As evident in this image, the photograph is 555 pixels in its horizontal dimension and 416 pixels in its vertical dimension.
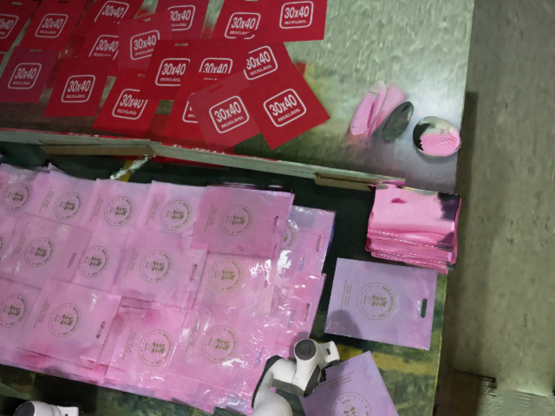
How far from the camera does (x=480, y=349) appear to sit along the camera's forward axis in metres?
2.873

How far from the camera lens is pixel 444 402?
280.5 cm

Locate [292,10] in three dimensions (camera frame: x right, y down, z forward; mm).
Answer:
(82, -1070, 3064)

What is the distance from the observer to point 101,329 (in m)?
2.484

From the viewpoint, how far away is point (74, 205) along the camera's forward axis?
280.6cm

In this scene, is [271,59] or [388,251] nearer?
[388,251]

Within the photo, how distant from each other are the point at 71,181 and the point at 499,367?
2.351m

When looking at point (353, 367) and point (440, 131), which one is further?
point (440, 131)

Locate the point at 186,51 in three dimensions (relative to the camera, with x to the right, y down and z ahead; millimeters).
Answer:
(-497, -859, 3099)

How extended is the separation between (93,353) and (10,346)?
0.418 m

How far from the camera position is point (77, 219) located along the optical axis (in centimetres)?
276.6

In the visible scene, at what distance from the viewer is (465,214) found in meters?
3.202

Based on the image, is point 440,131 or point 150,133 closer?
point 440,131

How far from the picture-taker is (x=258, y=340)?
231.2 cm

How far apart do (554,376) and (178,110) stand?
2.294 m

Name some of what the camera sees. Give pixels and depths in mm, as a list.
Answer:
- pink plastic bag [241,224]: 2551 mm

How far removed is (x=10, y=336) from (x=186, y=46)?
1728mm

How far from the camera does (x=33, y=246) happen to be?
8.995 ft
